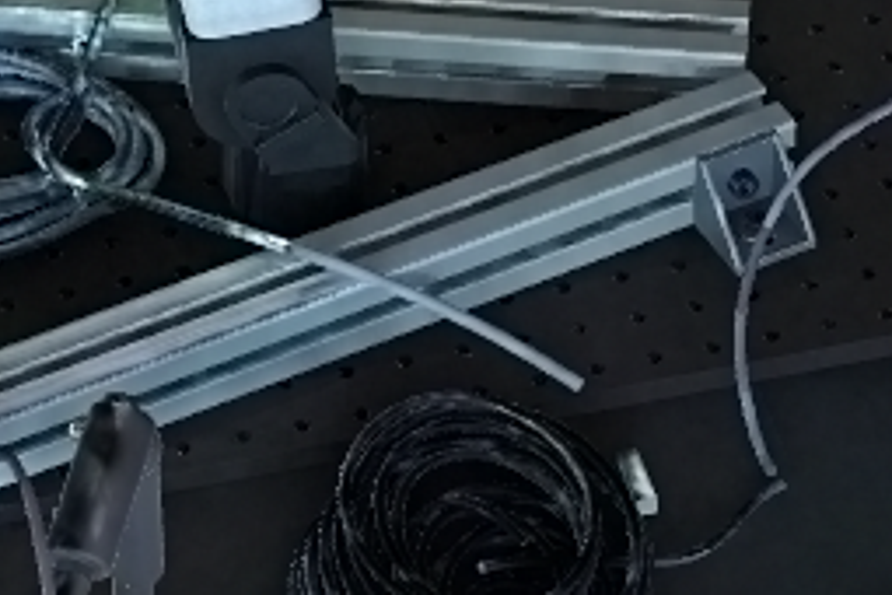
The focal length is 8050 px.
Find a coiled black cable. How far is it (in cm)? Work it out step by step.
Position in the image: (498, 435)
Edge pixels: (336, 493), (629, 493)
Apparent size = 629 − 336 = 293 px
Actual size ≈ 11.9 cm
Distance = focal length × actual size ÷ apparent size = 8050 × 11.9 ÷ 293 = 326.9 cm
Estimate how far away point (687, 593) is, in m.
3.269
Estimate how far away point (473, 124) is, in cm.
346.5
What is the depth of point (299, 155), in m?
3.368
